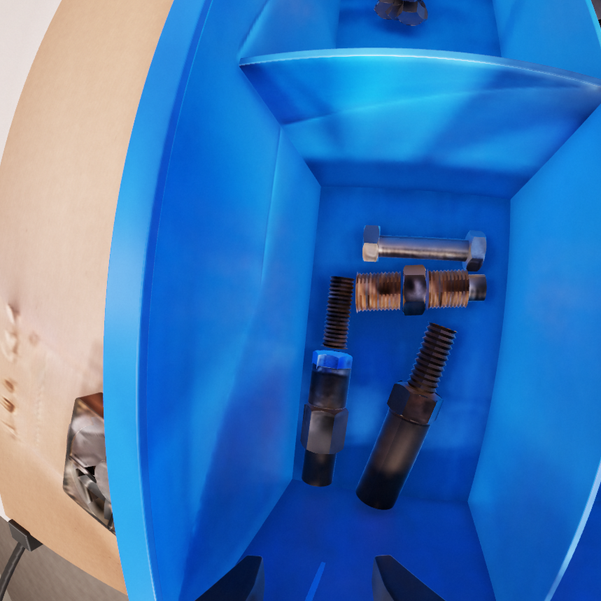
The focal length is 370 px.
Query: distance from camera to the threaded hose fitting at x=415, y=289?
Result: Approximately 6.4 inches
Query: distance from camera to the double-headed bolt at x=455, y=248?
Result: Approximately 6.5 inches
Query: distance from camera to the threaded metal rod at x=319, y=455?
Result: Approximately 6.8 inches
